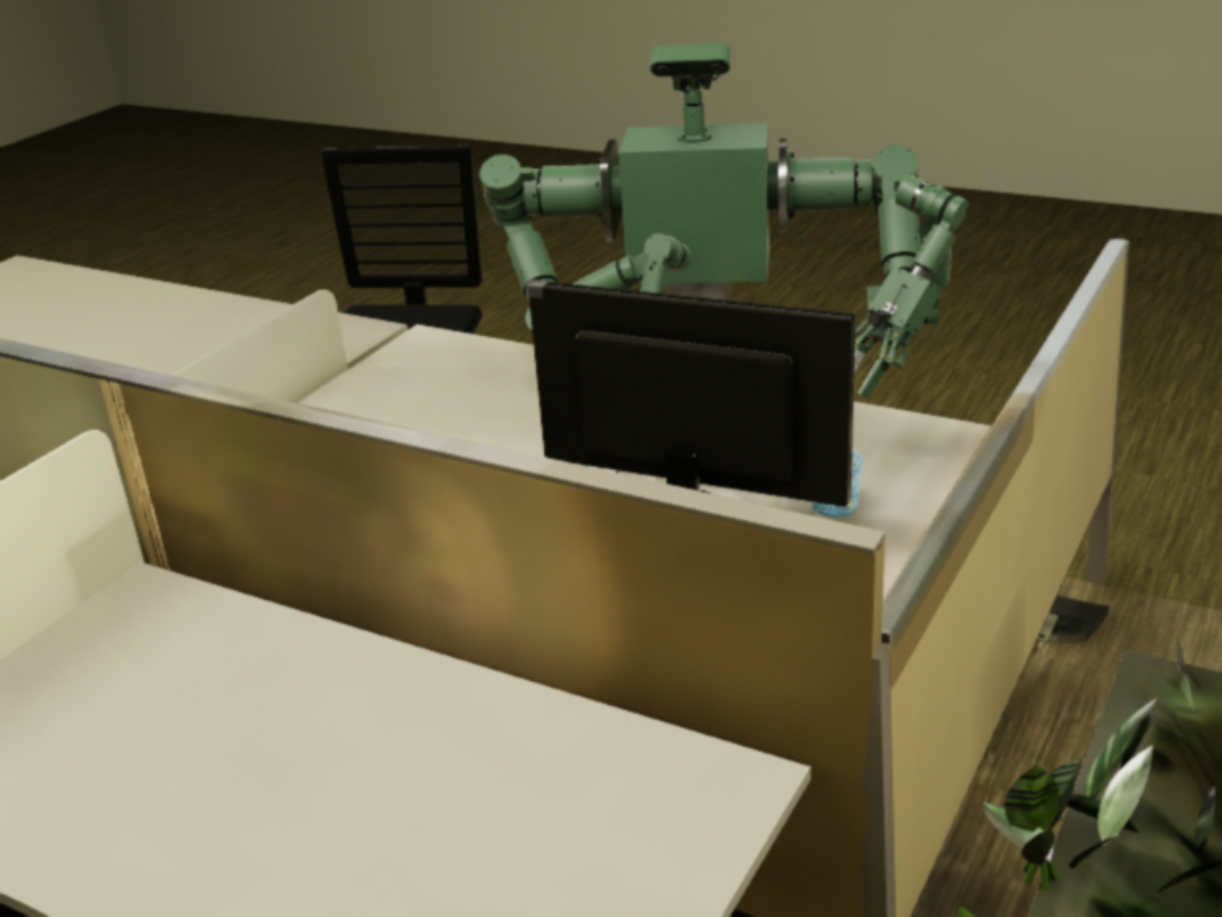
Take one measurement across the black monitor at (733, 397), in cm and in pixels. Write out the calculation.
Real size ≈ 56.2 cm
Edge pixels: (536, 376), (852, 410)
Size in pixels = √((852 - 536)² + (410 - 376)²) = 318 px
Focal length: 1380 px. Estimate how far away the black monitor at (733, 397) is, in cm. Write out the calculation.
Depth = focal length × real size / size in pixels = 1380 × 56.2 / 318 = 243.9 cm
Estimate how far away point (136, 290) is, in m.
3.61
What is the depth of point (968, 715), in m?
2.48
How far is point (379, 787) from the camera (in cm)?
205.3
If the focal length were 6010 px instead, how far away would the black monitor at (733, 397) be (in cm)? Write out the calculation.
Depth = focal length × real size / size in pixels = 6010 × 56.2 / 318 = 1062.1 cm
